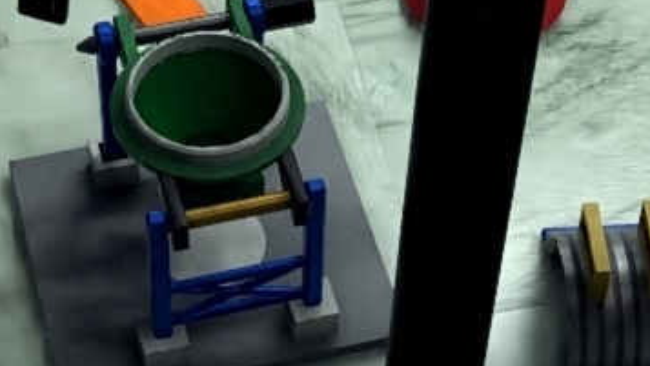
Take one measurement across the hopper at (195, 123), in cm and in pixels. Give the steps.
True size: about 12.2 cm
Endpoints: (116, 139), (305, 101)
Apparent size = sqrt((305 - 116)^2 + (139 - 101)^2) = 193 px
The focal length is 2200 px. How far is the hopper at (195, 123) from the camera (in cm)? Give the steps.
Distance = focal length * true size / apparent size = 2200 * 12.2 / 193 = 139.1 cm
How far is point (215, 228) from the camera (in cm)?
150.6
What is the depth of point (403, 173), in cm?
156.0
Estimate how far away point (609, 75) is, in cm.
163.1
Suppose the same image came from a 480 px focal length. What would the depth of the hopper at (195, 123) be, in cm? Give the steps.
Distance = focal length * true size / apparent size = 480 * 12.2 / 193 = 30.3 cm
